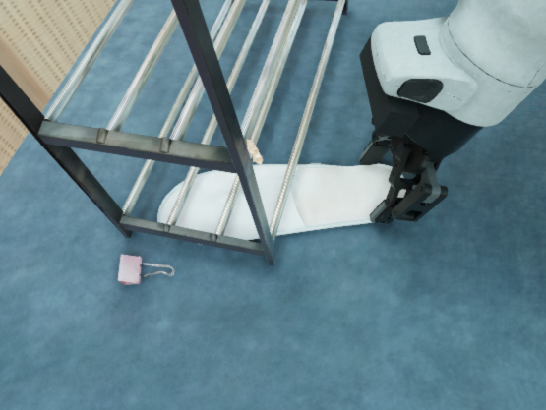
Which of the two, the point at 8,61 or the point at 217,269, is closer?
the point at 217,269

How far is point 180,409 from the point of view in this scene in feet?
1.46

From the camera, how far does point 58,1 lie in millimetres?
1035

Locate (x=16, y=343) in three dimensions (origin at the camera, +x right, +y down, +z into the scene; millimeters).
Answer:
(-274, 148, 505)

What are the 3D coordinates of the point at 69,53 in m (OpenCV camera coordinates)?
(-0.483, -0.360, 1.109)

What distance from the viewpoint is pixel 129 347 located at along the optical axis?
484mm

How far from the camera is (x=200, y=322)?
1.593 feet

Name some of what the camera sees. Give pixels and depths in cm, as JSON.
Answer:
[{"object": "shoe rack", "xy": [242, 149], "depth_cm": 33.2}, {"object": "pink binder clip", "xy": [133, 270], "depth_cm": 52.0}]

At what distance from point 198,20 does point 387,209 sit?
30.1 cm

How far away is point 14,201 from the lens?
604 mm

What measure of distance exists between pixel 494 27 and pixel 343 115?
11.41 inches

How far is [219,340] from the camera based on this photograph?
47.2cm

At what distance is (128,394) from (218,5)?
1.920 ft

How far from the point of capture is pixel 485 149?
1.757ft

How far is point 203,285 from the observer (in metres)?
0.51

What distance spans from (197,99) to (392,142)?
0.684ft

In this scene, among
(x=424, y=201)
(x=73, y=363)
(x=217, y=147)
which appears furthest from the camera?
(x=73, y=363)

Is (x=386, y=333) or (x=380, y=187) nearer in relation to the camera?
(x=386, y=333)
